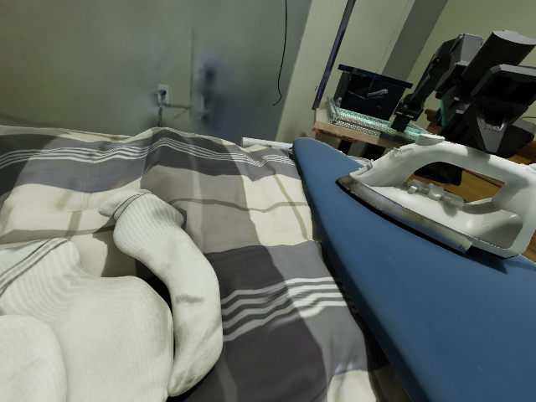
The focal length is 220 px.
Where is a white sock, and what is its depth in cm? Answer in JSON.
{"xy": [136, 229], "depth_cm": 21.2}
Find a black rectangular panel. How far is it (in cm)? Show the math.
Pixel: (342, 68)
Edges: (338, 66), (412, 86)
Apparent size = sqrt((412 - 338)^2 + (86 - 66)^2) = 77 px
Actual size ≈ 38.6 cm
Distance = focal length * actual size / apparent size = 220 * 38.6 / 77 = 110.3 cm
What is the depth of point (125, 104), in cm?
138.8
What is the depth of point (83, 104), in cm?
130.5
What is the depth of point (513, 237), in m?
0.277
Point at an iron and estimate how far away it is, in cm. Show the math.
Pixel: (432, 219)
Edges: (423, 238), (457, 144)
Apparent size = sqrt((457 - 423)^2 + (238 - 144)^2) = 100 px
Actual size ≈ 13.8 cm
Distance = focal length * actual size / apparent size = 220 * 13.8 / 100 = 30.4 cm
